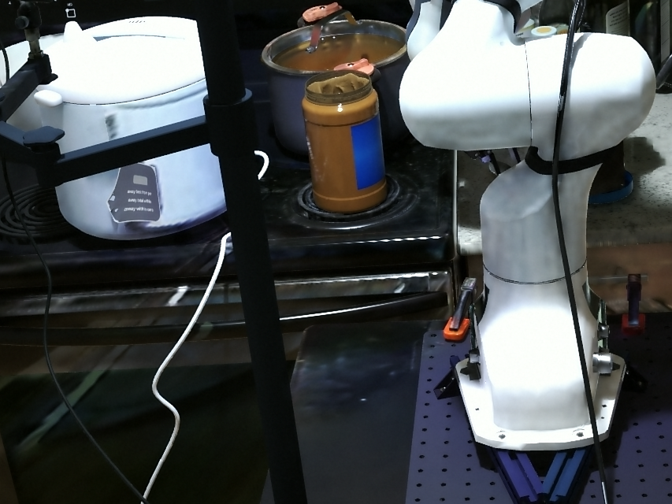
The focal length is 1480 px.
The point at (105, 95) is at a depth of six feet.
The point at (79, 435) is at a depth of seven feet.
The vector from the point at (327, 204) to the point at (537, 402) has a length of two feet.
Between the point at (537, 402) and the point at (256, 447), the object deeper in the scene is the point at (256, 447).
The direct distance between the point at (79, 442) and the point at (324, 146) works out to two feet.
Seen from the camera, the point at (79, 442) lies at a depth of seven feet.
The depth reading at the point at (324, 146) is seven feet.
